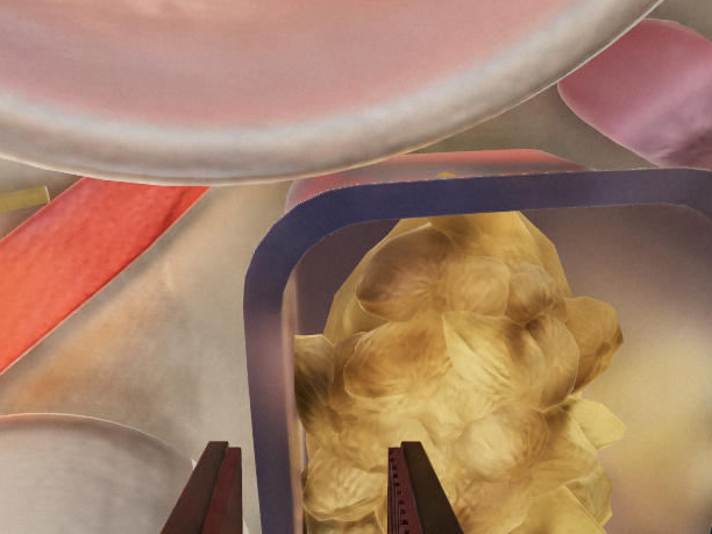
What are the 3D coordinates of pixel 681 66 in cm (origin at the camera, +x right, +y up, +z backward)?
(8.7, 5.4, -23.0)

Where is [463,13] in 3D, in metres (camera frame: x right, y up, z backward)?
(0.017, 0.041, -0.136)

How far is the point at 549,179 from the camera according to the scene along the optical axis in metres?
0.179

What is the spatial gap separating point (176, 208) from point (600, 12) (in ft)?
0.500

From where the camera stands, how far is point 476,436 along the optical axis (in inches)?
8.10

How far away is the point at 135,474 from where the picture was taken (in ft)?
0.826

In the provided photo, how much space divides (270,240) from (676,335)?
113 mm

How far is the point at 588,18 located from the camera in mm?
126

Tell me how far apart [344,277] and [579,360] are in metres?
0.079

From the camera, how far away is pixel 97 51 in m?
0.128

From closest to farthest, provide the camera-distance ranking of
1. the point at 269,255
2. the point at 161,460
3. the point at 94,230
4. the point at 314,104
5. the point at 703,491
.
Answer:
the point at 314,104, the point at 269,255, the point at 703,491, the point at 94,230, the point at 161,460

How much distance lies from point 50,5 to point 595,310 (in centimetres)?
16.0

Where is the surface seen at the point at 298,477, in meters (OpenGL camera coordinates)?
(-0.015, -0.056, -0.225)

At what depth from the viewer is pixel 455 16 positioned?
136 mm

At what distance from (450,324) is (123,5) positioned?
108mm

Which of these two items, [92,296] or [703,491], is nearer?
[703,491]

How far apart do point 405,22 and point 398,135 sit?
0.081 feet

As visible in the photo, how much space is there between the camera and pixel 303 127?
0.123m

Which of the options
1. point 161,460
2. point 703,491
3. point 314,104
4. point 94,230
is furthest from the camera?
point 161,460

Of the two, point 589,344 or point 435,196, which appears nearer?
point 435,196

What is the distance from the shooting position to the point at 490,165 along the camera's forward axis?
0.749ft

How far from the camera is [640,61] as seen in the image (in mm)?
232

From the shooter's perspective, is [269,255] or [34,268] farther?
[34,268]
